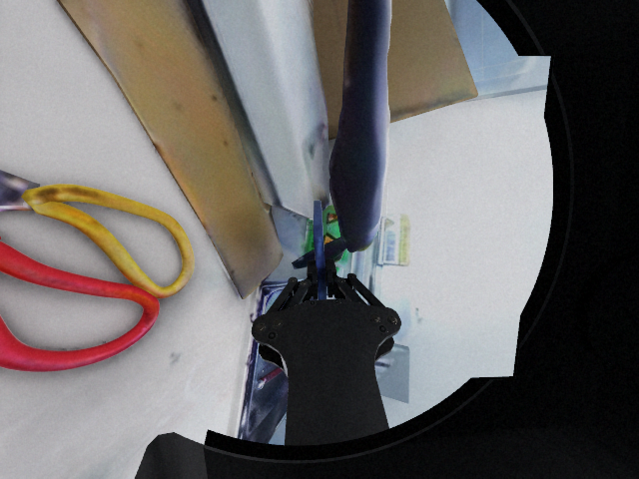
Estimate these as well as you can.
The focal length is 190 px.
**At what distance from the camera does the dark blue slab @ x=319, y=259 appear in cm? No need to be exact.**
16 centimeters

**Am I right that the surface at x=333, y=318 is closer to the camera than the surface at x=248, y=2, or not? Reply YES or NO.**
YES

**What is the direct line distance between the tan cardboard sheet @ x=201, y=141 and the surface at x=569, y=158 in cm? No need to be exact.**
24 centimeters

